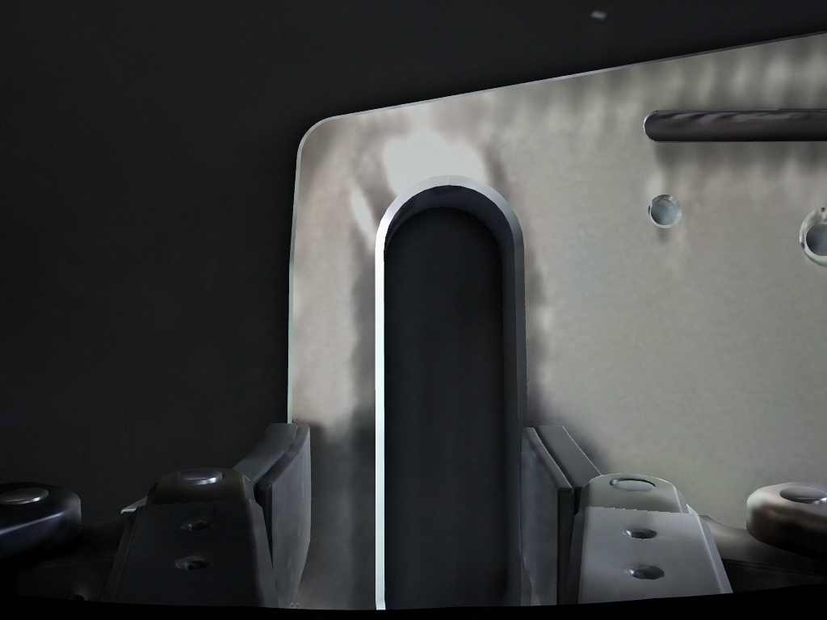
how much sideways and how much vertical for the gripper to target the point at <543, 55> The lateral and vertical move bringing the gripper in line with the point at <543, 55> is 3 cm right and 8 cm up.
whats the distance to the point at <521, 35> from the gripper fingers The point at <521, 35> lies roughly 10 cm from the fingertips.
Estimate the left/right move needed to align the gripper with the point at <521, 285>. Centering the tool tip on the point at <521, 285> calls for a sideways translation of 2 cm right.
Along the approach direction, how far must the gripper still advance to reach the point at <543, 55>? Moving straight along its axis, the tool tip reaches the level of the point at <543, 55> after 5 cm.
wrist cam says up or down from the gripper axis for the point at <521, 285>? To point straight at the point at <521, 285>, the robot's hand shifts in its camera picture up.
